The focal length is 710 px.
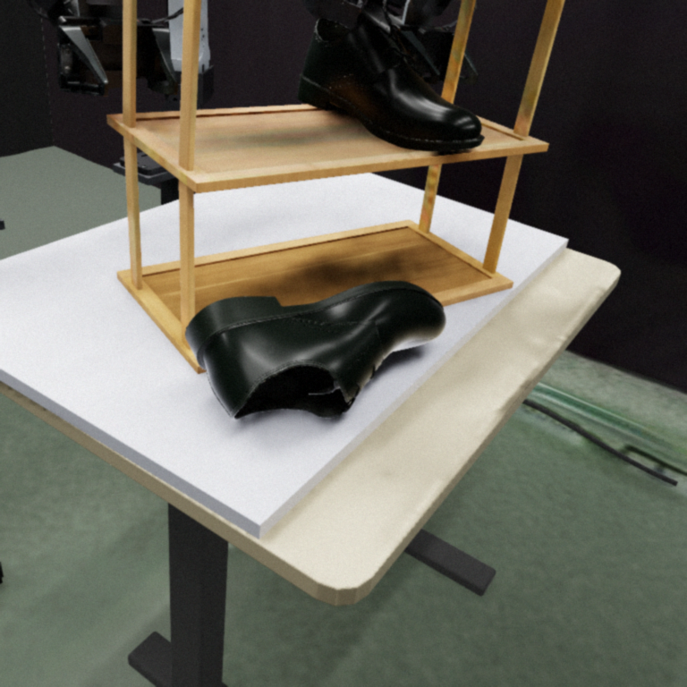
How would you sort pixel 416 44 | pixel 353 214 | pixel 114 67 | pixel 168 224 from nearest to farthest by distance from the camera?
pixel 114 67 < pixel 416 44 < pixel 168 224 < pixel 353 214

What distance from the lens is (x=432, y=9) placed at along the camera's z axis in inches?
37.52

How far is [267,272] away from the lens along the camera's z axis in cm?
90.3

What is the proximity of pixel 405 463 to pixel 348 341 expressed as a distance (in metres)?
0.127

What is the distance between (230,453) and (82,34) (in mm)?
449

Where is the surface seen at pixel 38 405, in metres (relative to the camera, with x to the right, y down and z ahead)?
(-0.291, 0.059, 0.676)

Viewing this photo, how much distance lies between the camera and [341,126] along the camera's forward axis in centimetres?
83.6

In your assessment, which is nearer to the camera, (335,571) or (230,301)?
(335,571)

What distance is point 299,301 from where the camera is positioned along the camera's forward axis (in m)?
0.849

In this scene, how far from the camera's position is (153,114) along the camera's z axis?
77.8 centimetres

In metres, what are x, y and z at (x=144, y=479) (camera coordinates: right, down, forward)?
(-0.175, 0.120, 0.622)

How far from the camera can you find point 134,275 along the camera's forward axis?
2.680ft

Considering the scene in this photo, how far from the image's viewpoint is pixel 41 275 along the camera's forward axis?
0.843 m

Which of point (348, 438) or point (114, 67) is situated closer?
point (348, 438)

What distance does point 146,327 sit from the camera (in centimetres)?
77.4

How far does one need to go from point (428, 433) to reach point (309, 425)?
12.3 centimetres

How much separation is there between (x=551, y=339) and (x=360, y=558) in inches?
17.75
